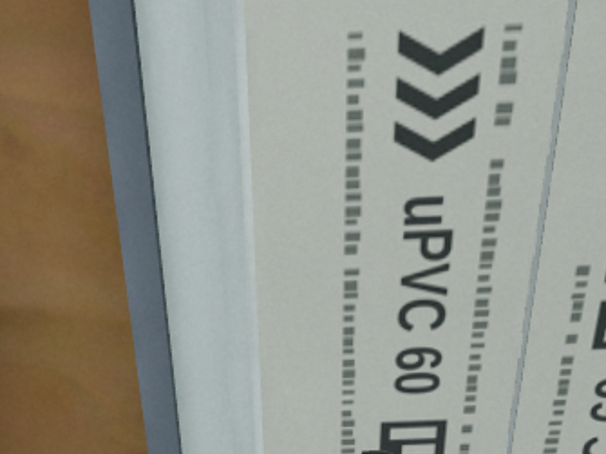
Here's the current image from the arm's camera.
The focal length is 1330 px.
Q: What's the depth of the spot at pixel [444, 449] in this frame? I need it in millimetres.
A: 209
Q: i need the depth for the spot at pixel [219, 15]
I need it in millimetres.
A: 185
Q: Estimate how far from the lens the spot at pixel [424, 24] is. I need it in millimetres.
A: 160
Q: Answer this for the image: the spot at pixel [362, 51] closer to the camera than the spot at pixel [416, 371]?
A: Yep
Q: Work out how far the spot at pixel [194, 199] is from the camera's viewpoint. I need it in millimetres.
A: 209
Q: Compute the depth of the spot at pixel [252, 42] in camera coordinates. I need it in millimetres.
A: 160
Q: What's the spatial distance between the spot at pixel [194, 199] and the spot at pixel [362, 51]? I need it in millimetres.
A: 56
Q: What's the distance between the spot at pixel [416, 371] and the spot at pixel [424, 24]? I need it in millimetres.
A: 59
